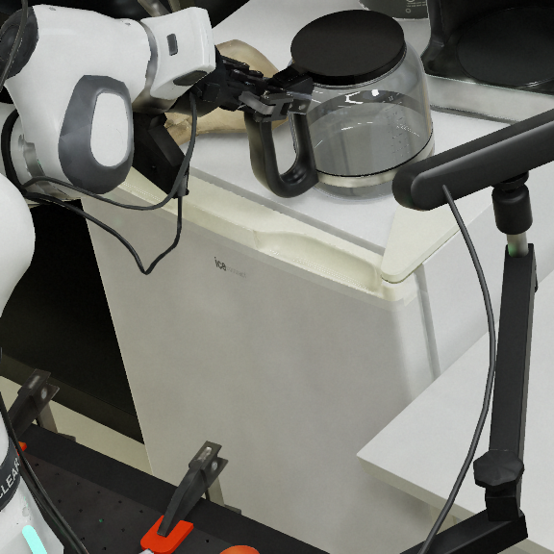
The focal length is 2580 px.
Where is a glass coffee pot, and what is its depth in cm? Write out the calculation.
Pixel: (379, 86)
Endpoints: (322, 16), (350, 201)
Apparent span = sqrt((350 - 322)**2 + (201 - 16)**2) = 187 px
Physical span ~ 19.5 cm
Depth = focal length * physical span / apparent span = 2580 * 19.5 / 187 = 269.0 cm
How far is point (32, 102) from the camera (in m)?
2.374
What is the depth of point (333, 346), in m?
2.711
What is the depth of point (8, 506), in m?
2.119
